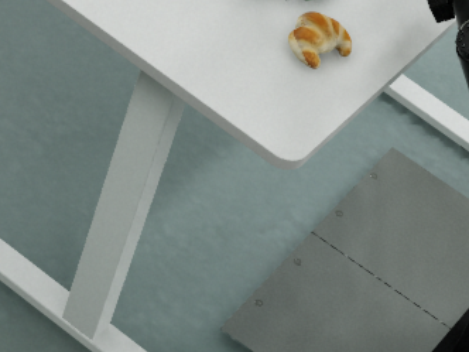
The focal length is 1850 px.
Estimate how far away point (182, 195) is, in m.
3.568
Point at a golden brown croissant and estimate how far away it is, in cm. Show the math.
Location: (314, 41)
Edge pixels: (307, 12), (324, 53)
Apparent span = sqrt((324 - 307)^2 + (53 - 12)^2) = 44 px
Real span: about 6.8 cm
Depth = focal length * real span / apparent span = 1850 * 6.8 / 44 = 285.9 cm
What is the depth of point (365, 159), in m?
3.788
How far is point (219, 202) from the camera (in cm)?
358.4
